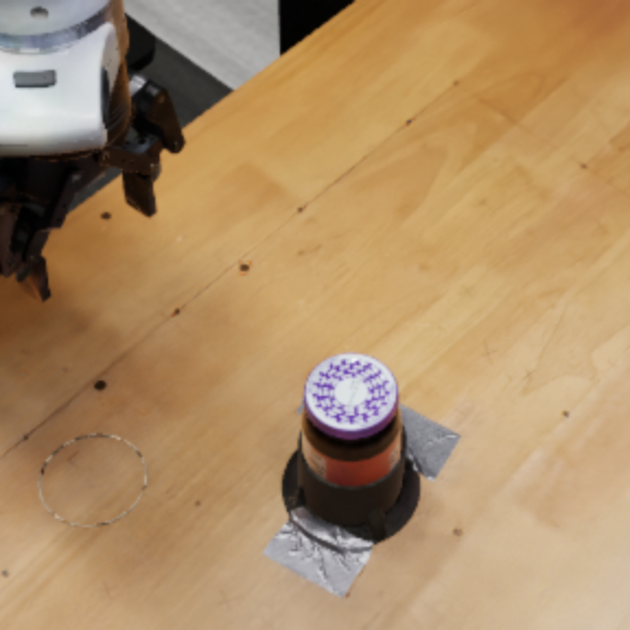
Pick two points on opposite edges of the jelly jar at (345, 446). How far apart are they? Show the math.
Actual size ≈ 6.9 cm
Endpoints: (302, 448), (400, 445)
Size in the image = √((400 − 302)² + (448 − 445)²) = 98 px
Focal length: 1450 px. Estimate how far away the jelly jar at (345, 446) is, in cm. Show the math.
Distance = focal length × actual size ÷ size in the image = 1450 × 6.9 ÷ 98 = 102.1 cm
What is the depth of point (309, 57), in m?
1.374
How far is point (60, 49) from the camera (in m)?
0.744
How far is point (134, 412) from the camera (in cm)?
113.4
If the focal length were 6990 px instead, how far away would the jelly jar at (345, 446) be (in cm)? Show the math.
Distance = focal length × actual size ÷ size in the image = 6990 × 6.9 ÷ 98 = 492.2 cm
